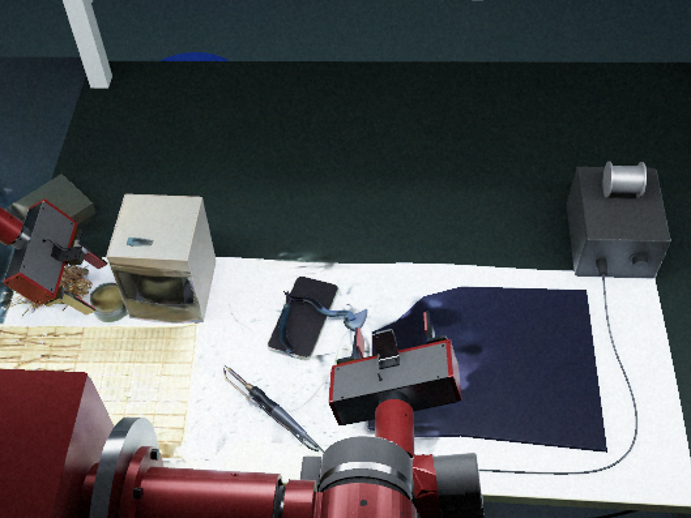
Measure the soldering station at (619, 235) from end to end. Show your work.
Actual size ≈ 19.3 cm
Edges: (619, 165), (619, 277)
Size in the image = 277 − 165 = 112 px
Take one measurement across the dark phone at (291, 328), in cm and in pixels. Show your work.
Actual size ≈ 8.2 cm
Edges: (275, 322), (318, 339)
Size in the image = √((318 − 275)² + (339 − 322)²) = 46 px
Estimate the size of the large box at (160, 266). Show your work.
Actual size ≈ 22.3 cm
Edges: (158, 322), (163, 195)
Size in the image = √((163 − 158)² + (322 − 195)²) = 127 px
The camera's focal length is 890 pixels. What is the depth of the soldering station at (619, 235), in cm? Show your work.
Depth = focal length × actual size / size in the image = 890 × 19.3 / 112 = 153.4 cm
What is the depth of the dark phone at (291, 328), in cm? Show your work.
Depth = focal length × actual size / size in the image = 890 × 8.2 / 46 = 158.7 cm
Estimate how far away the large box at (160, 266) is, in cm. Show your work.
Depth = focal length × actual size / size in the image = 890 × 22.3 / 127 = 156.3 cm
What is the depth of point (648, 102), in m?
1.783
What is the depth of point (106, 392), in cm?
147.8
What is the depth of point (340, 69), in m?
1.911
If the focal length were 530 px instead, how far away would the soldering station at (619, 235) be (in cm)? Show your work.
Depth = focal length × actual size / size in the image = 530 × 19.3 / 112 = 91.3 cm
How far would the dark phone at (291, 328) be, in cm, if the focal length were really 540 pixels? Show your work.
Depth = focal length × actual size / size in the image = 540 × 8.2 / 46 = 96.3 cm
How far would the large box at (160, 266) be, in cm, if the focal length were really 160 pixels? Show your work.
Depth = focal length × actual size / size in the image = 160 × 22.3 / 127 = 28.1 cm
